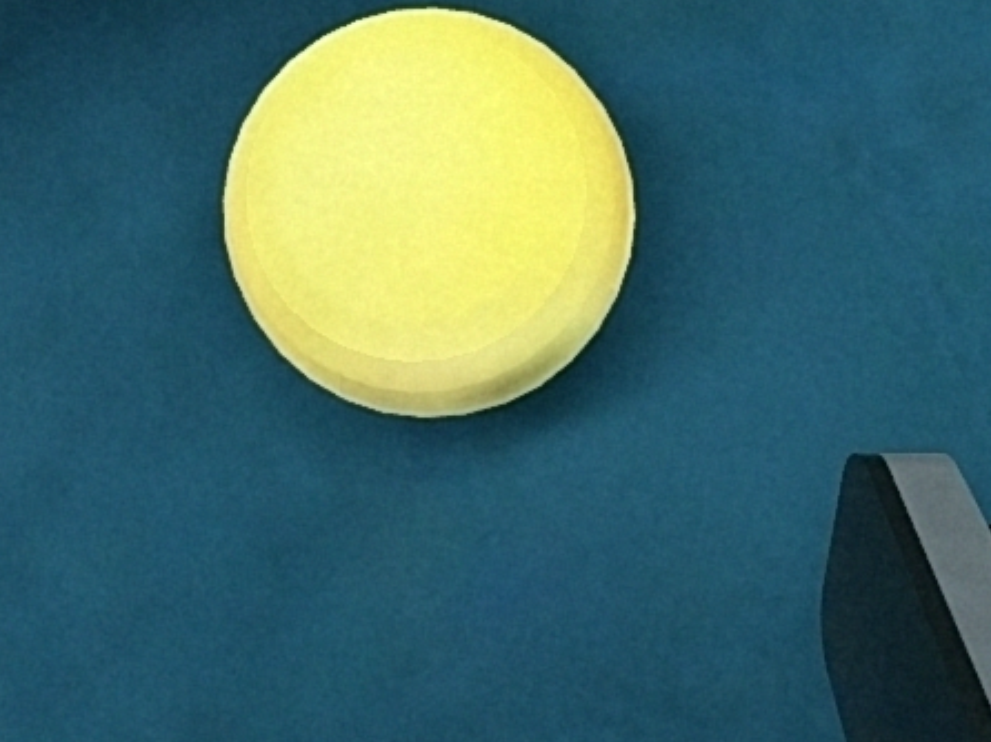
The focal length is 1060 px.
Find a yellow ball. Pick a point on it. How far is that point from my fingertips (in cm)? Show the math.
Where the fingertips would meet: pixel (345, 503), depth ≈ 9.0 cm
Yellow ball: pixel (438, 132), depth ≈ 11.3 cm
Forward = object depth - fingertip depth = 11.3 - 9.0 = 2.3 cm
Right of the fingertips ≈ 0.5 cm
Down from the fingertips ≈ -3.5 cm
Distance = sqrt(forward^2 + right^2 + down^2) = sqrt(2.3^2 + 0.5^2 + (-3.5)^2) = 4.2 cm
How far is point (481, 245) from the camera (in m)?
0.11
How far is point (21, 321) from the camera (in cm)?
16.0
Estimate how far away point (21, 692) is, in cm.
15.6
